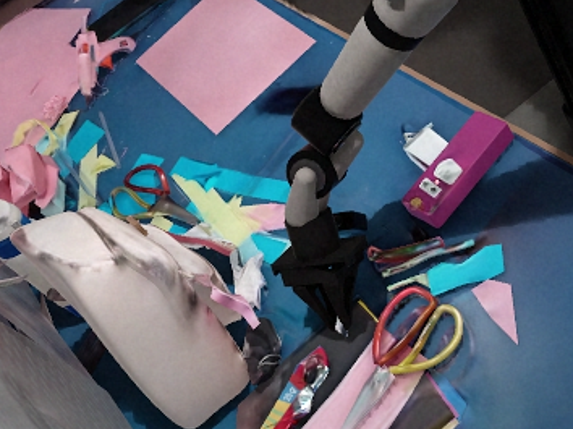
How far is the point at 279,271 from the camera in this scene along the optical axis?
1.229 metres

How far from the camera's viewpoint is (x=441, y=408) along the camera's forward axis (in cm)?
114.5

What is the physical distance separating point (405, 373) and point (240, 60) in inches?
26.21

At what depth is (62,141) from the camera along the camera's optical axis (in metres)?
1.768

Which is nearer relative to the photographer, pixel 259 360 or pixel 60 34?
pixel 259 360

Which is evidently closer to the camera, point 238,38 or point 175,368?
point 175,368

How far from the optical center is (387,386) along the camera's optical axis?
1182 mm

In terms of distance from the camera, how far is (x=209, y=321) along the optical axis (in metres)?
1.234

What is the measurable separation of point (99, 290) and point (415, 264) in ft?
1.220

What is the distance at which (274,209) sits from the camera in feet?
4.717

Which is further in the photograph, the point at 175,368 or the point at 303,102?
the point at 175,368

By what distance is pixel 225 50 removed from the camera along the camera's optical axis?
1691 mm

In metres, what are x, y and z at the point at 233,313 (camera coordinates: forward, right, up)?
(1.309, -0.065, -0.122)

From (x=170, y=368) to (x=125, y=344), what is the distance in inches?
2.54

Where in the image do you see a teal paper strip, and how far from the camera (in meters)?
(449, 279), 1.229 meters

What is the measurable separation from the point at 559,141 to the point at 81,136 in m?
0.886

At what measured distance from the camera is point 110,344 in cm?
118.8

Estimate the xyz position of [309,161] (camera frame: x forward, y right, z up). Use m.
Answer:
(1.152, 0.026, 0.059)
